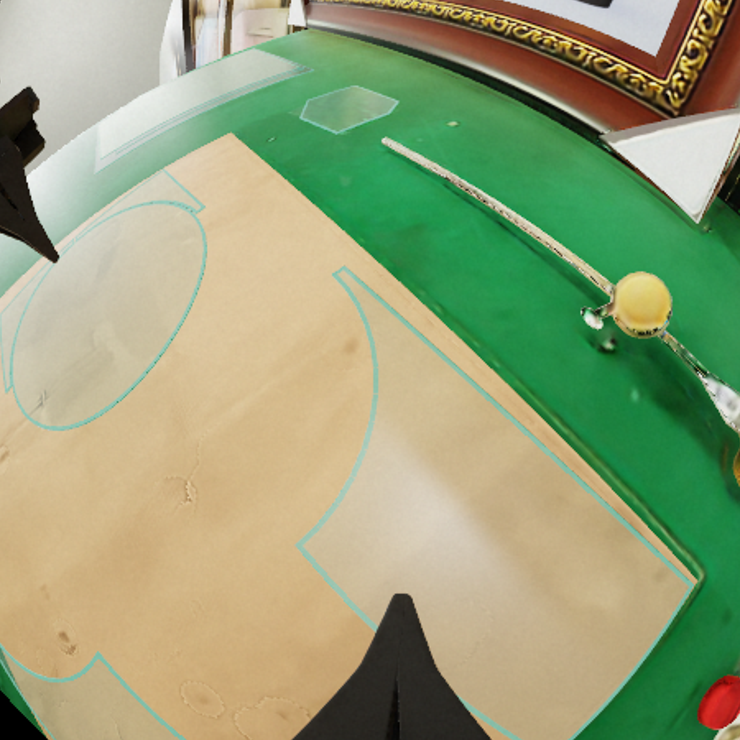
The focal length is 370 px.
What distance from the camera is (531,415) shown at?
0.146 metres

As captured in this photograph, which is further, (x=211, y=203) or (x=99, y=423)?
(x=211, y=203)

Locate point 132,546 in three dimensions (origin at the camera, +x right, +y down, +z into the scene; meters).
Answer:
(-0.110, 0.081, 0.133)

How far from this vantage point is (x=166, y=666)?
0.108 metres

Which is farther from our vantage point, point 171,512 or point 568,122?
point 568,122

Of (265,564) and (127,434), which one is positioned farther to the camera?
(127,434)

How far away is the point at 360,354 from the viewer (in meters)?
0.166

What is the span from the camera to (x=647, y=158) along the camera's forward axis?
198mm

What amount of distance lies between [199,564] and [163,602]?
2.8cm

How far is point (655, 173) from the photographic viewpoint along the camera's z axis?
19.9 cm

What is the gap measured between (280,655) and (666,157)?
15.16 inches

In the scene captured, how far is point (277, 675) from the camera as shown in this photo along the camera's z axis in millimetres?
108

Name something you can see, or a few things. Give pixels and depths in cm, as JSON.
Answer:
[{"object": "small clear hexagonal scrap", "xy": [324, 109], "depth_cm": 28.8}, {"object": "brown plywood board", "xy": [201, 563], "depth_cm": 13.0}, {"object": "clear glass offcut", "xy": [9, 319], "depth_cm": 20.3}, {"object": "clear glass disc", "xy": [107, 318], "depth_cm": 18.8}]

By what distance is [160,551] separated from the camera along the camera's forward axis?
0.433ft

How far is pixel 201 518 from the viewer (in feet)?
0.453

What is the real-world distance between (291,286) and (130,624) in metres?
0.186

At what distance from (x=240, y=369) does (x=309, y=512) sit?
7.3 centimetres

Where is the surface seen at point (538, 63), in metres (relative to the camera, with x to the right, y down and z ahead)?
(0.151, -0.289, 0.236)
